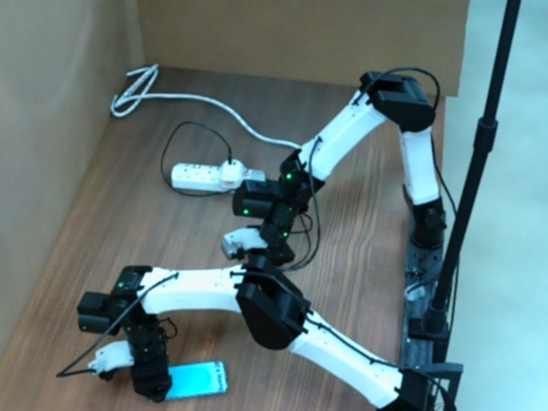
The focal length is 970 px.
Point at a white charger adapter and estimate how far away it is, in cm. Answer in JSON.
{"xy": [227, 174], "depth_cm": 212.7}
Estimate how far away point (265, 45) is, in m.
2.444
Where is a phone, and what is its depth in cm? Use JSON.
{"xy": [195, 377], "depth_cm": 178.0}
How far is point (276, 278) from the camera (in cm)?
152.5
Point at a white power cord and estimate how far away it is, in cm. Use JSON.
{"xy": [145, 76], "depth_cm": 246.0}
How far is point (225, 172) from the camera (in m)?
2.130
